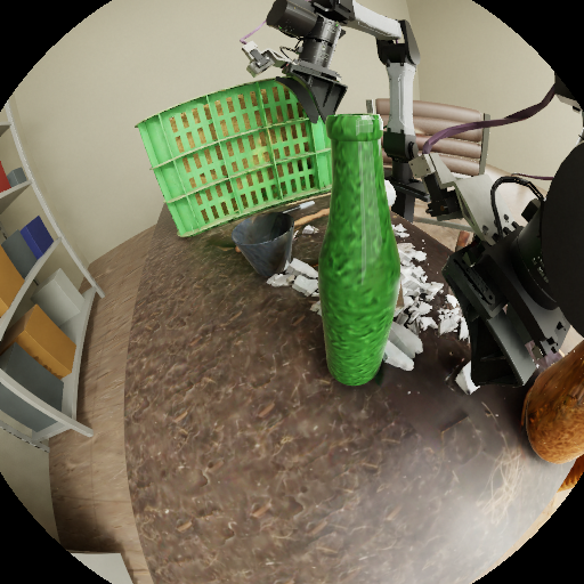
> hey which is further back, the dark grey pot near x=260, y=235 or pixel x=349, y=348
dark grey pot near x=260, y=235
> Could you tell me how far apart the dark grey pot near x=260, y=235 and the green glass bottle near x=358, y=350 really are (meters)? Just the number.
0.277
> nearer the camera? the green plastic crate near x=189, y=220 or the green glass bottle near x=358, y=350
green glass bottle
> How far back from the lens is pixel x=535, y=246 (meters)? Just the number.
0.081
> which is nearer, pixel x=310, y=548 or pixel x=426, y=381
pixel x=310, y=548
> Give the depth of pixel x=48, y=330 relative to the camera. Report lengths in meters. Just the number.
0.640
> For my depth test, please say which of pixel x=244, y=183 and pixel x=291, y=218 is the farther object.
pixel x=244, y=183
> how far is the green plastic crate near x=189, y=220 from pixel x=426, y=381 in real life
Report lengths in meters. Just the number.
0.544
